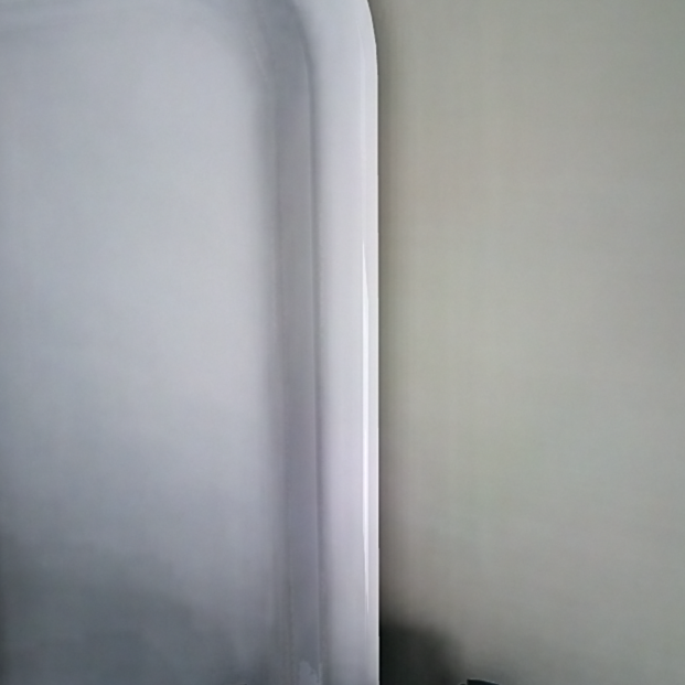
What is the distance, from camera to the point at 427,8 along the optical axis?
0.095 metres

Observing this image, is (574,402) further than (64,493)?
No

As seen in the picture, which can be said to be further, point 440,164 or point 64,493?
point 64,493

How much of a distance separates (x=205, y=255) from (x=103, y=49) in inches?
1.32

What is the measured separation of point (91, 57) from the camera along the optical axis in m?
0.107

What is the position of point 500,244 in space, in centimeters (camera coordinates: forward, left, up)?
(9.7, -2.1, 1.3)

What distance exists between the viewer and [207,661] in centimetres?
11.7

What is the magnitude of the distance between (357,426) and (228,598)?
0.043 m

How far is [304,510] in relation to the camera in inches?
4.02

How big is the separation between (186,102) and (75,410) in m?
0.052

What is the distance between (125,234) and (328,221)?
0.038 meters

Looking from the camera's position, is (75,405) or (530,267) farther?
(75,405)

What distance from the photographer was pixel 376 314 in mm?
91

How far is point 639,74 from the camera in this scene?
8.9cm

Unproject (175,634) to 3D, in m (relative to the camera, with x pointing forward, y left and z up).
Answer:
(0.118, 0.028, -0.049)

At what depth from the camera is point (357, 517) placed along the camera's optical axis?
94 millimetres

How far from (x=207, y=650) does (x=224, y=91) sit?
0.088 metres

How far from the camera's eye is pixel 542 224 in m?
0.095

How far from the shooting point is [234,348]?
0.107 metres

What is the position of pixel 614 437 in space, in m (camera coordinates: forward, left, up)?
(0.096, -0.037, -0.013)

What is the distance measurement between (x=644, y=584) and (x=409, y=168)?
0.066 m
